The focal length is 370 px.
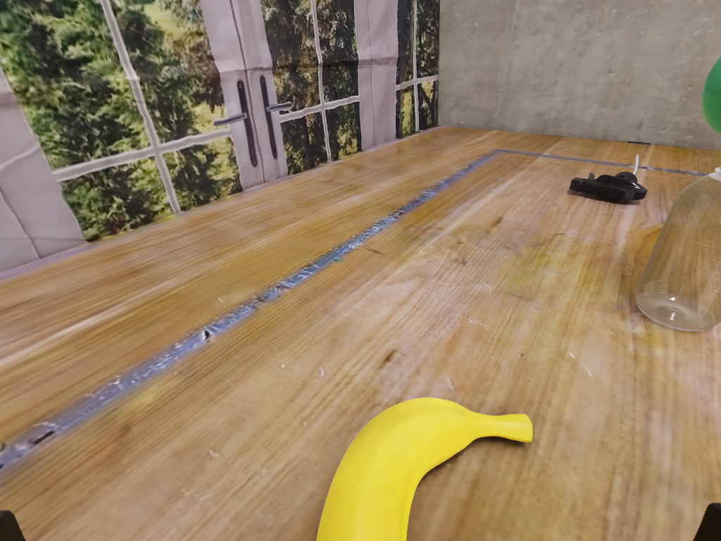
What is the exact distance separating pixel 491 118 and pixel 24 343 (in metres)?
1.061

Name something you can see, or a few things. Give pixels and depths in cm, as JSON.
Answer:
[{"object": "yellow toy banana", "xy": [386, 499], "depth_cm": 15.6}]

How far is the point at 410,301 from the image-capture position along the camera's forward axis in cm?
33.4

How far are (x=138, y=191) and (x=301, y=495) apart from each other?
44.7 centimetres

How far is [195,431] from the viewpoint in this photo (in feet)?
0.733

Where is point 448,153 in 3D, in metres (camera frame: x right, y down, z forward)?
(0.190, -0.250, 0.793)

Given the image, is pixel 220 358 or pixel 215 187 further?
pixel 215 187

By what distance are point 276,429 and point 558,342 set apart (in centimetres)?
21.5

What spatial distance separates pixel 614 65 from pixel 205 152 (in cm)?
87.6

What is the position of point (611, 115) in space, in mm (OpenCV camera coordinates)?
(578, -356, 850)

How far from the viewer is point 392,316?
1.033ft

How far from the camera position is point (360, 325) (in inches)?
12.02

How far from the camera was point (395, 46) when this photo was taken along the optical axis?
83.2 cm

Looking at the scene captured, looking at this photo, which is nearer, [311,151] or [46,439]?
[46,439]

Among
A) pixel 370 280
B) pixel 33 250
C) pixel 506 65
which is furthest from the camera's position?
pixel 506 65

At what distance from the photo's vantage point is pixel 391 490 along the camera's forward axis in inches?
6.31

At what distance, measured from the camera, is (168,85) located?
47.2 cm

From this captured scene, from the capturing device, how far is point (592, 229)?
452 mm
